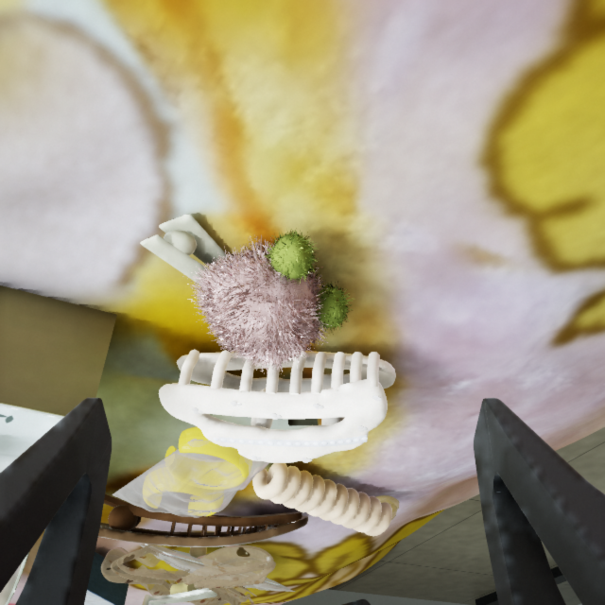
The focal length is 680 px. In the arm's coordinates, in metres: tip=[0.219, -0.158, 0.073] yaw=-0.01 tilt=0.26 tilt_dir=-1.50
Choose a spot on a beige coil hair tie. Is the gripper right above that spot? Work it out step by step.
Beige coil hair tie: pixel (312, 490)
Spot straight below the gripper: (289, 184)
Gap right in the image ≈ 0.008 m
Gap up in the image ≈ -0.159 m
Image right, in the arm's axes = (cos(yaw), sin(yaw)) = (cos(-0.01), sin(-0.01)) = (1.000, -0.010)
Image up, in the arm's axes = (-sin(yaw), cos(yaw)) = (0.010, 1.000)
Move = gap right × image right + gap up × image up = 0.008 × (1.000, -0.010) + (-0.159) × (0.010, 1.000) = (0.006, -0.159) m
Target = tip + move = (0.219, -0.158) + (0.006, -0.159) = (0.225, -0.317) m
Length of the move = √(0.006² + (-0.159)²) = 0.159 m
Lined up (within 0.02 m)? 0.159 ≥ 0.02, so no
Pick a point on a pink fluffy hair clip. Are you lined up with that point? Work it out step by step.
Pink fluffy hair clip: pixel (255, 320)
Spot straight below the gripper: (289, 184)
Gap right in the image ≈ -0.010 m
Gap up in the image ≈ -0.025 m
Image right, in the arm's axes = (cos(yaw), sin(yaw)) = (cos(-0.01), sin(-0.01)) = (1.000, -0.010)
Image up, in the arm's axes = (-sin(yaw), cos(yaw)) = (0.010, 1.000)
Move = gap right × image right + gap up × image up = -0.010 × (1.000, -0.010) + (-0.025) × (0.010, 1.000) = (-0.010, -0.025) m
Target = tip + move = (0.219, -0.158) + (-0.010, -0.025) = (0.209, -0.183) m
Length of the move = √((-0.010)² + (-0.025)²) = 0.027 m
Lined up (within 0.02 m)? 0.027 ≥ 0.02, so no
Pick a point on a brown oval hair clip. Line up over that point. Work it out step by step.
Brown oval hair clip: pixel (116, 526)
Spot straight below the gripper: (289, 184)
Gap right in the image ≈ -0.079 m
Gap up in the image ≈ -0.175 m
Image right, in the arm's axes = (cos(yaw), sin(yaw)) = (cos(-0.01), sin(-0.01)) = (1.000, -0.010)
Image up, in the arm's axes = (-sin(yaw), cos(yaw)) = (0.010, 1.000)
Move = gap right × image right + gap up × image up = -0.079 × (1.000, -0.010) + (-0.175) × (0.010, 1.000) = (-0.081, -0.174) m
Target = tip + move = (0.219, -0.158) + (-0.081, -0.174) = (0.138, -0.332) m
Length of the move = √((-0.081)² + (-0.174)²) = 0.192 m
Lined up before the move (within 0.02 m)? 0.192 ≥ 0.02, so no
